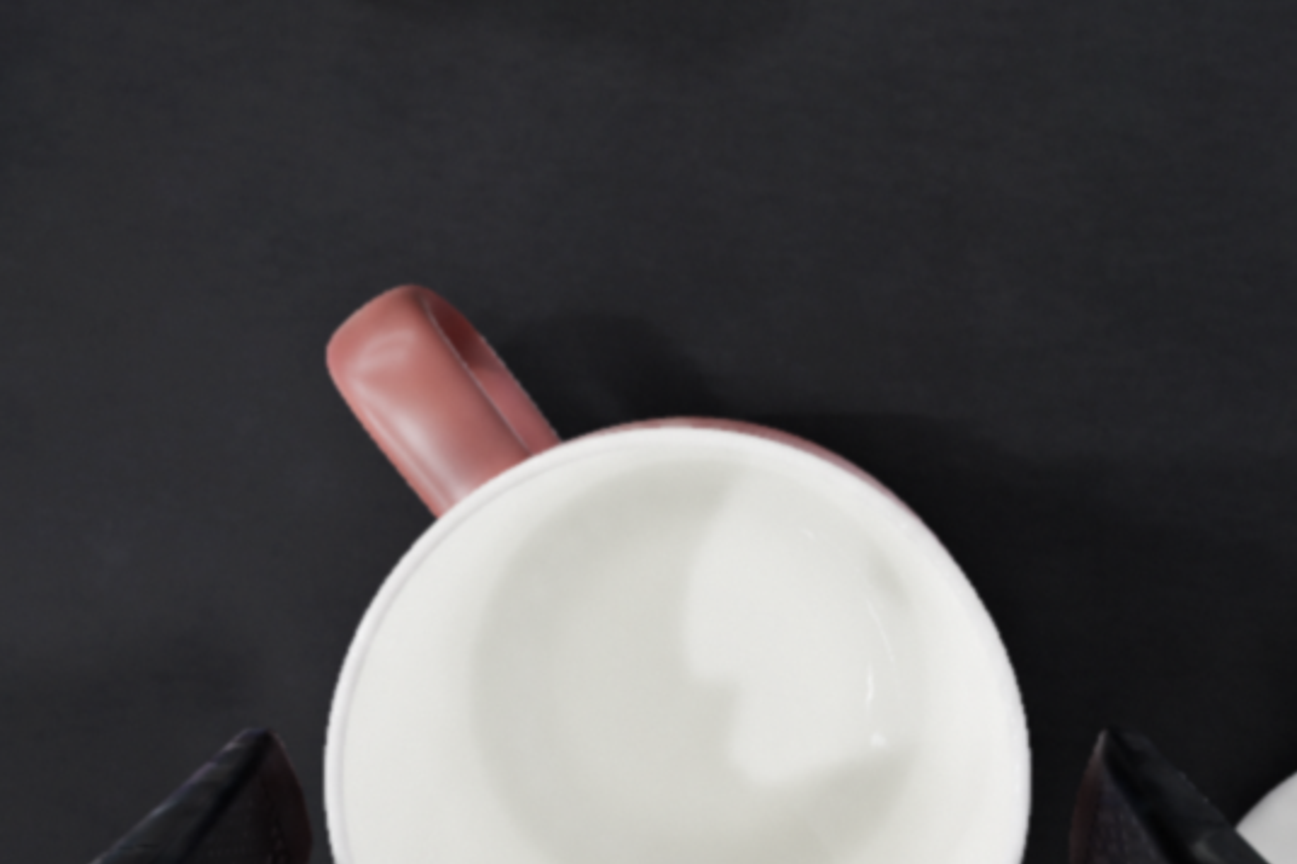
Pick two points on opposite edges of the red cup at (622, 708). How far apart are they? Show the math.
True size: about 7.9 cm
Edges: (331, 707), (1023, 711)
Apparent size = sqrt((1023 - 331)^2 + (711 - 707)^2) = 692 px
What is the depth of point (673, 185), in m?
0.21
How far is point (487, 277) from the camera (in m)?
0.21
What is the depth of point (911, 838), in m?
0.18
